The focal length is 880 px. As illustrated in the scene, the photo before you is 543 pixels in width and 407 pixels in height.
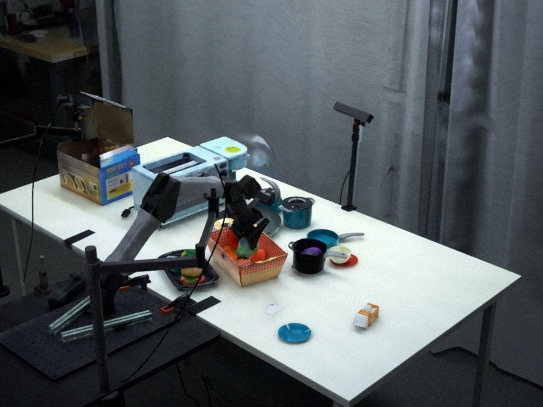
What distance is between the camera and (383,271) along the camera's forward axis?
2980 millimetres

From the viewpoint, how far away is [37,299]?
2760 mm

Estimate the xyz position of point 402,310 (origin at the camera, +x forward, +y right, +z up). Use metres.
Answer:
(2.760, 0.410, -0.334)

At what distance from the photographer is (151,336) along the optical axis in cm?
257.9

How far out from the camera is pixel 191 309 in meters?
2.766

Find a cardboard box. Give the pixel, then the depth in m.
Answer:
(111, 168), 3.411 m

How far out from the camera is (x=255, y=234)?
9.476 feet

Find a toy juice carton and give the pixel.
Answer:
(368,315)

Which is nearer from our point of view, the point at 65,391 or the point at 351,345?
the point at 65,391

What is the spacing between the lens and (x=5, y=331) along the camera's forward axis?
255.9cm

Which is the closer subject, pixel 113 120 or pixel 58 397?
pixel 58 397

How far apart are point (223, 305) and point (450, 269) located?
2.593ft

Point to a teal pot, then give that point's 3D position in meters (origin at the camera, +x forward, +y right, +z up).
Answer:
(300, 223), at (3.240, 0.106, -0.073)

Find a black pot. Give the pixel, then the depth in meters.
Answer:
(304, 266), 2.931 meters

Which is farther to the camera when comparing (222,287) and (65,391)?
(222,287)

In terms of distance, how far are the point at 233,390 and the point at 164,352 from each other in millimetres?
1204

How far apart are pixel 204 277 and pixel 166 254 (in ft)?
0.640

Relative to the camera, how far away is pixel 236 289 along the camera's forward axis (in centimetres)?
287.6

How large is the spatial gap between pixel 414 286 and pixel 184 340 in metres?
0.801

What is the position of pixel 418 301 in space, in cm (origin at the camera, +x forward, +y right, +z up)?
(280.5, 46.6, -31.2)

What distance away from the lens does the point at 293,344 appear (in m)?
2.595

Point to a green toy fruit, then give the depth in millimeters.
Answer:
(243,254), 2898 millimeters
